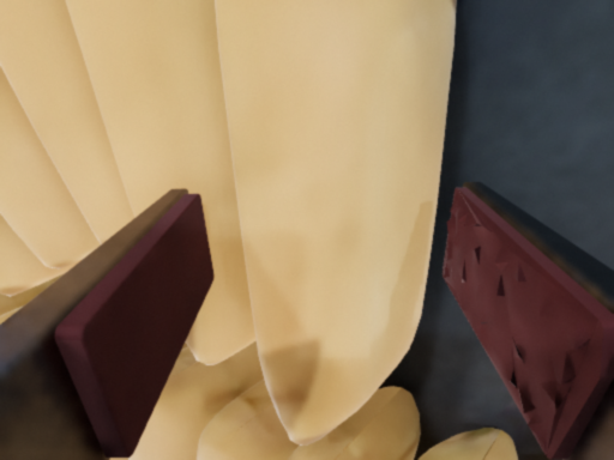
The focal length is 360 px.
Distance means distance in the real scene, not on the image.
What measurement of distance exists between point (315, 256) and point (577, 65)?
0.078 m

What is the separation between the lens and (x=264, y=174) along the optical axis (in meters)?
0.073

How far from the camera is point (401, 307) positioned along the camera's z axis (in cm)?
9.7

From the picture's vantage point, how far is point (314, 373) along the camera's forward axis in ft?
0.302

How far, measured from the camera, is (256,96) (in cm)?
6.7

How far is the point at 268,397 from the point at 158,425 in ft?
0.136

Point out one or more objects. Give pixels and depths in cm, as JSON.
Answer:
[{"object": "elongated pastry", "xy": [319, 211], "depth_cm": 7.4}]

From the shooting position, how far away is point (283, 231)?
0.077m

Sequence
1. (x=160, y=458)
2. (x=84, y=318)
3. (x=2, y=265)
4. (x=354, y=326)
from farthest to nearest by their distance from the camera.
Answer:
(x=160, y=458) → (x=2, y=265) → (x=354, y=326) → (x=84, y=318)

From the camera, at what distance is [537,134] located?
95 mm

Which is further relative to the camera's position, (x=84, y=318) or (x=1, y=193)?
(x=1, y=193)

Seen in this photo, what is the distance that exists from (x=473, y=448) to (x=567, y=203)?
91 mm

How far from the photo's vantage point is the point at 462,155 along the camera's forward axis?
103 mm

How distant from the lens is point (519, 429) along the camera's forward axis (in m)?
0.137

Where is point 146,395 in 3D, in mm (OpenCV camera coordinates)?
(-22, 23, 51)

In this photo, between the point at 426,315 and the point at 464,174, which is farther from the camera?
the point at 426,315

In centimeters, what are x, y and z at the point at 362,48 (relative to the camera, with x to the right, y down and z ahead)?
(1.0, -3.2, 6.3)
